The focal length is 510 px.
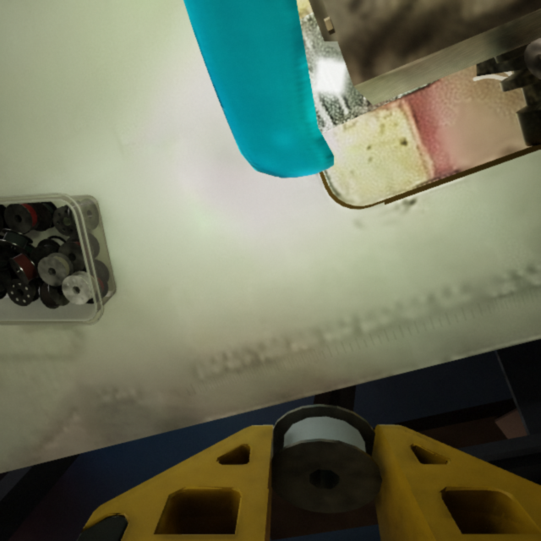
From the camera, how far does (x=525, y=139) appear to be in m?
0.166

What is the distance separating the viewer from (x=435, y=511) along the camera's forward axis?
74 mm

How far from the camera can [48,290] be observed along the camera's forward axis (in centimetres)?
34.4

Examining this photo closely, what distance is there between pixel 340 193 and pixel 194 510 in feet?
0.818

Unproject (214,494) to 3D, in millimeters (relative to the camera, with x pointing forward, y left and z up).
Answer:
(80, 9, -35)

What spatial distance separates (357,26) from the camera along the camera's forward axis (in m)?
0.092

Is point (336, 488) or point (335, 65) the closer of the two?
point (336, 488)

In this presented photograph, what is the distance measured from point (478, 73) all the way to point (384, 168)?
0.132 metres

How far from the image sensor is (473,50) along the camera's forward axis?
0.109 m

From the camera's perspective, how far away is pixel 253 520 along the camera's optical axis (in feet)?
0.237

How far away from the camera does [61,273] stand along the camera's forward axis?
1.110ft

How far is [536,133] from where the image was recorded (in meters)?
0.160

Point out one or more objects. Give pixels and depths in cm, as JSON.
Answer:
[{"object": "grey bobbin", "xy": [310, 479], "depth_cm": 9.9}]

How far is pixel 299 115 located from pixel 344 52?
5.1 centimetres

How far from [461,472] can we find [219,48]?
0.373 ft

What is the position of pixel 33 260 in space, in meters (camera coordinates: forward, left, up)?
(0.351, 0.163, 0.007)

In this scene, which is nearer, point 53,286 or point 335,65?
point 335,65
